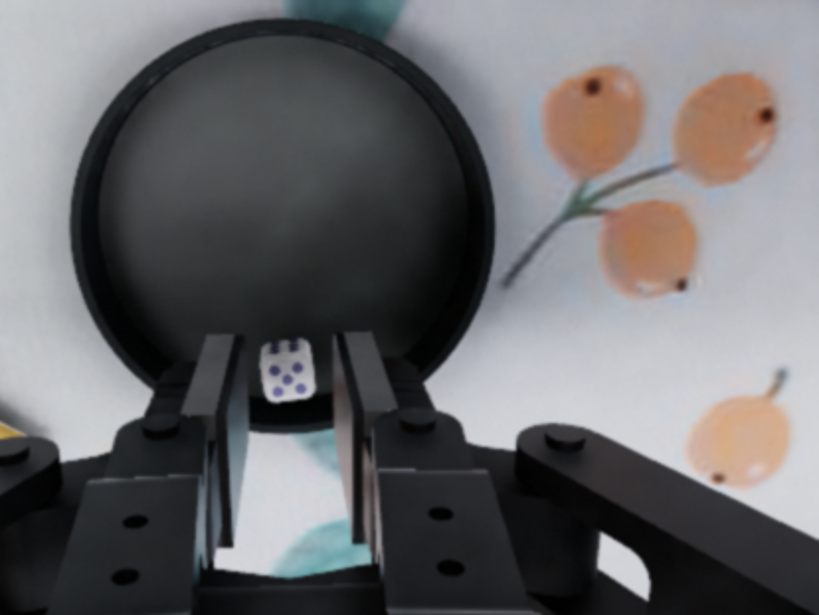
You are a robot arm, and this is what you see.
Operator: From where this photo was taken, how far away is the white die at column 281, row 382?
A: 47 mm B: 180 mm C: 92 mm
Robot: B
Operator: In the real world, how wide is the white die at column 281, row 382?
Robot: 11 mm
